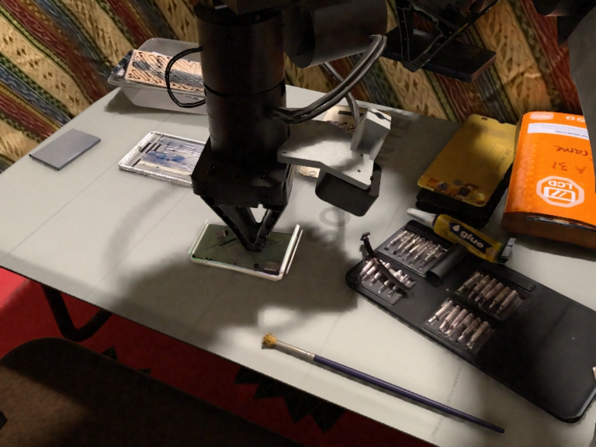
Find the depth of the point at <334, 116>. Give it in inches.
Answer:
Roughly 28 in.
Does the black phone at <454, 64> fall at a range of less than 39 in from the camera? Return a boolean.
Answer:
True
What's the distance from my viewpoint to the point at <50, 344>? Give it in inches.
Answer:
Roughly 24 in.
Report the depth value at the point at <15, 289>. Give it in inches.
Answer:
Roughly 32 in.
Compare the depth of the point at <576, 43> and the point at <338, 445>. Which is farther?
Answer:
The point at <338, 445>.
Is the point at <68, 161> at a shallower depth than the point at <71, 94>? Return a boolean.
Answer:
True
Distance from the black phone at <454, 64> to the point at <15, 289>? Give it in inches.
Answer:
Roughly 24 in.
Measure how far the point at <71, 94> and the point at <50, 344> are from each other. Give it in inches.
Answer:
Roughly 16 in.
